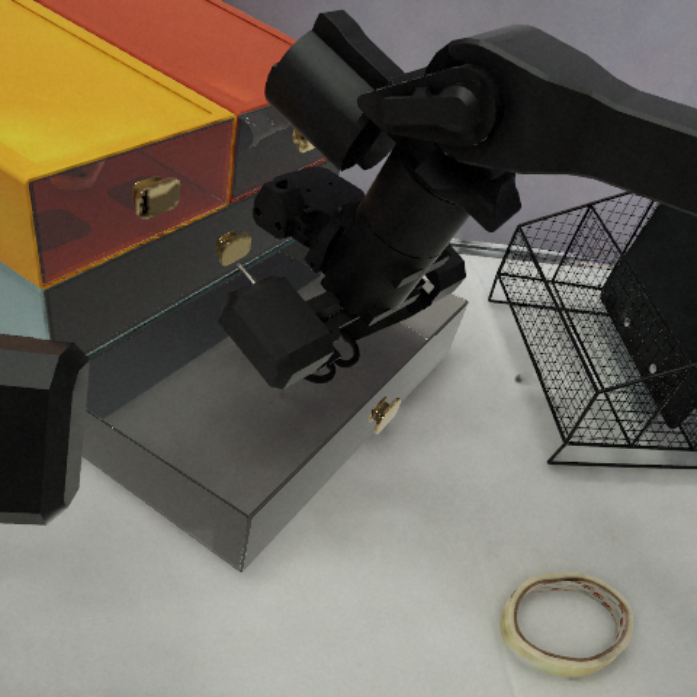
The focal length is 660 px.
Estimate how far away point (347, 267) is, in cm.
40.2
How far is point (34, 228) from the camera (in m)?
0.38
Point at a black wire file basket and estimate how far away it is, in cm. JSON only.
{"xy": [662, 466], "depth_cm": 67.4}
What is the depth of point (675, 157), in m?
0.29
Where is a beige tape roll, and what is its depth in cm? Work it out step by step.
Pixel: (561, 667)
Endpoints: (502, 611), (631, 637)
Size in the image = sqrt((631 - 502)^2 + (637 - 611)^2) = 132 px
Actual size ≈ 10.3 cm
Depth = focal length * actual size / size in the image = 660 * 10.3 / 132 = 51.5 cm
